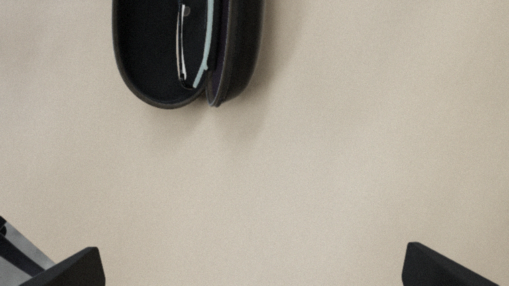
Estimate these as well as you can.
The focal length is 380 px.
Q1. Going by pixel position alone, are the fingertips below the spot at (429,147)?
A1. yes

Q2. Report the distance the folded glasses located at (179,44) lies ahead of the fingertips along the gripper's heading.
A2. about 7.4 in

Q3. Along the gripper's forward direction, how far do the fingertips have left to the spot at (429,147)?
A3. about 4.7 in

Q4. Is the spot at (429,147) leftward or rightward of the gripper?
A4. right

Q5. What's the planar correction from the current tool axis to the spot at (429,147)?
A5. right 4.2 in; down 0.8 in

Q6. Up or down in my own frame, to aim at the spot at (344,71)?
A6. up

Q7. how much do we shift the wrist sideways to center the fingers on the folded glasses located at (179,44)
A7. left 2.1 in

